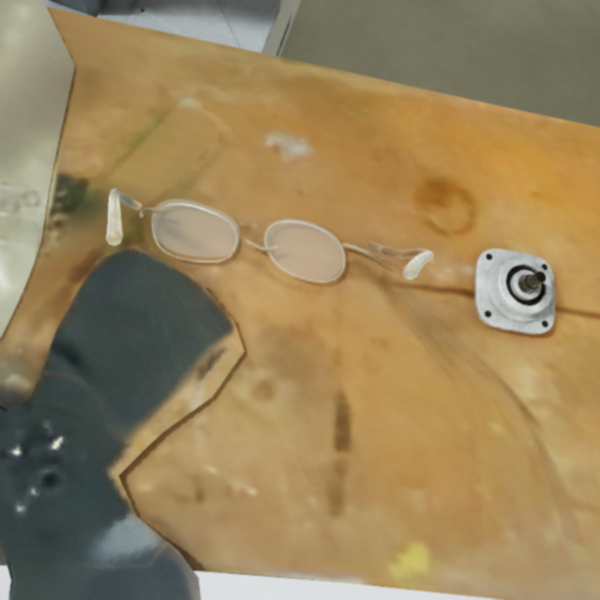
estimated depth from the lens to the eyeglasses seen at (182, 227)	14 inches
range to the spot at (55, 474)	12 inches
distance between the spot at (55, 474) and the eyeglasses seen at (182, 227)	6 inches
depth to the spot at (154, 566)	12 inches
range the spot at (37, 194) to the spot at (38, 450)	6 inches
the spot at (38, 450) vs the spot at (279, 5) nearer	the spot at (38, 450)
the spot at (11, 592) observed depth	11 inches
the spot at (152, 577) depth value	12 inches
